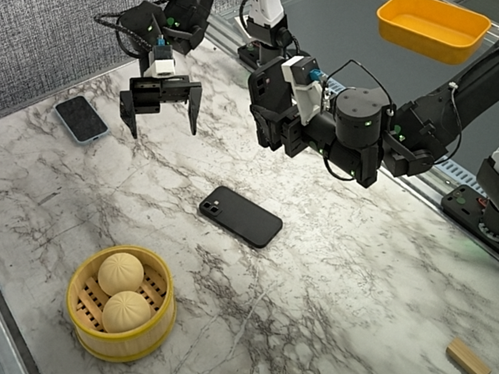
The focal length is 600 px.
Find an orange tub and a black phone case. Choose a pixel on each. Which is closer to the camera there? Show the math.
Orange tub: at (434, 39), depth ≈ 138.1 cm
Black phone case: at (242, 212), depth ≈ 109.6 cm
Depths: 109.6 < 138.1
Answer: black phone case
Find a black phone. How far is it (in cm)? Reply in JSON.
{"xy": [81, 116], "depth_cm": 132.5}
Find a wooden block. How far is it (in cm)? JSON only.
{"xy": [455, 346], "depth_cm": 87.7}
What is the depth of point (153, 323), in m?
0.872
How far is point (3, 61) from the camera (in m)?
1.372
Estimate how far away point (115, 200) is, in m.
1.148
